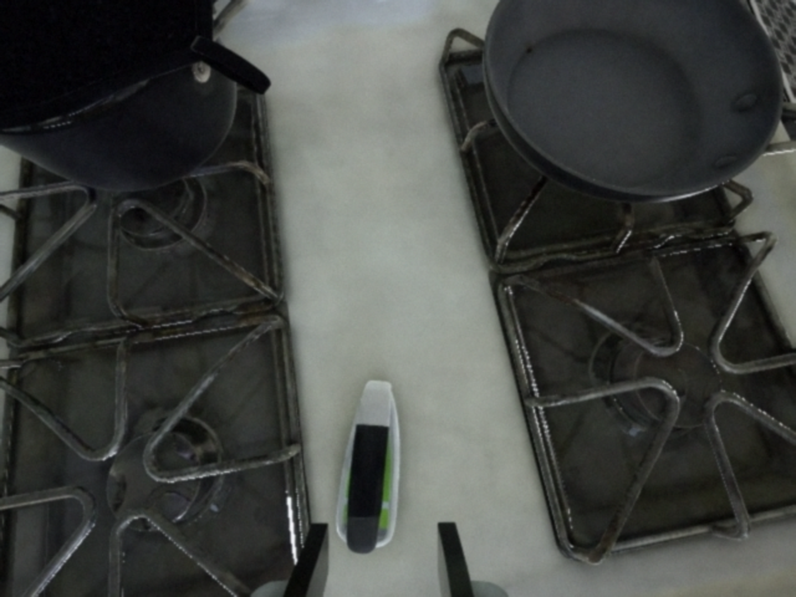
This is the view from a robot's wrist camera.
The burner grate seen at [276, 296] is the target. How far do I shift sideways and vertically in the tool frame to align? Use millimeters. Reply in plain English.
Go 91 mm to the left and 96 mm up.
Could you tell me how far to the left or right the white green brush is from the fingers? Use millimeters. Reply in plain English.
9 mm to the left.
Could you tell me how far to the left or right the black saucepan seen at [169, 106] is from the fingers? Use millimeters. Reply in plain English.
133 mm to the left.
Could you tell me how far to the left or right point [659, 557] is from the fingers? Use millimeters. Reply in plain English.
190 mm to the right.
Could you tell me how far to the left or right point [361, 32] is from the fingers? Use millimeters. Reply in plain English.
31 mm to the left.
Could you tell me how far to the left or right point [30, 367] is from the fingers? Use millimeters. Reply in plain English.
288 mm to the left.
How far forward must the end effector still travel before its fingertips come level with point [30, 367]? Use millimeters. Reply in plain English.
Approximately 137 mm.
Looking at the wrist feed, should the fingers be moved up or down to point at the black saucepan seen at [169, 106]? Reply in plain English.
Nudge it up.
